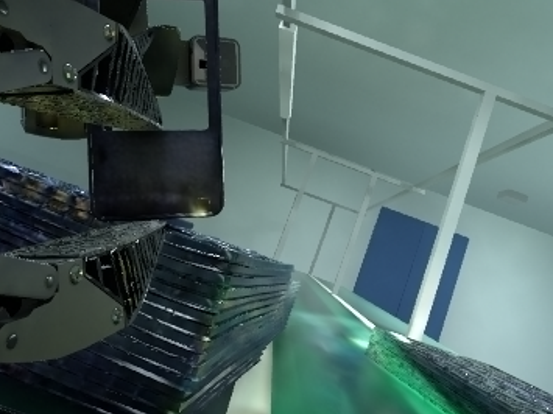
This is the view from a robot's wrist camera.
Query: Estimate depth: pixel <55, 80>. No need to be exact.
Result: Its depth is about 12 centimetres.
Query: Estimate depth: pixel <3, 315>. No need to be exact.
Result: Its depth is about 12 centimetres.
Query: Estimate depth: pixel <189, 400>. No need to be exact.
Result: Its depth is about 44 centimetres.
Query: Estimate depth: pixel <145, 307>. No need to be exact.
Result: Its depth is about 44 centimetres.
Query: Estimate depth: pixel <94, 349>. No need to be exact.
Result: Its depth is about 43 centimetres.
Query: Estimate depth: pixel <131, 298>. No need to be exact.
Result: Its depth is about 16 centimetres.
